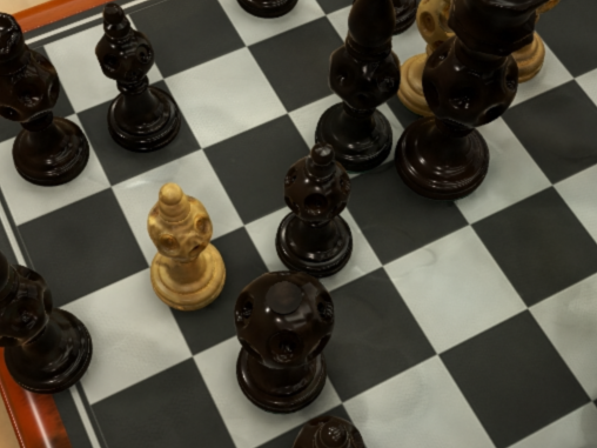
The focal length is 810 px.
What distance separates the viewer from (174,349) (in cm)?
29.4

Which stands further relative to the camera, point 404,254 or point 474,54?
point 404,254

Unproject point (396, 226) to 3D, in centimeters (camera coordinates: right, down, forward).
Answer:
(3.9, 0.1, 32.1)

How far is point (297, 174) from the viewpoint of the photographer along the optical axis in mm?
270

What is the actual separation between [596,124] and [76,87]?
220 millimetres

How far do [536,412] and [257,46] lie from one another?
19.1 cm

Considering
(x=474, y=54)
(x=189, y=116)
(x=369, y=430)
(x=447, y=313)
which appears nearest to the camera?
(x=474, y=54)

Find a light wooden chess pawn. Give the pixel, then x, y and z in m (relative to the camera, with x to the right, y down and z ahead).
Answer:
(185, 269), at (-0.040, 0.016, 0.289)

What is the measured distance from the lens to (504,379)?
0.293 meters

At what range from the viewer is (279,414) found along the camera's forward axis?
285mm

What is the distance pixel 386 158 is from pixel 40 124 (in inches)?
5.34

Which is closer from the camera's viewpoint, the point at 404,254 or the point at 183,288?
the point at 183,288

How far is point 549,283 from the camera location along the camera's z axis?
1.021 feet

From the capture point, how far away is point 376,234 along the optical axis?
0.319m

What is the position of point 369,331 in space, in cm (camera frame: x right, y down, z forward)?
(2.6, 3.9, 30.0)

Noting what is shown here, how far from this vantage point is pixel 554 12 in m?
0.373

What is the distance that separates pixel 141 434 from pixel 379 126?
5.90 inches

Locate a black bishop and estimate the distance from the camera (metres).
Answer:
(363, 128), 0.320 metres

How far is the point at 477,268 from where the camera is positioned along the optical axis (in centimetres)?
31.3
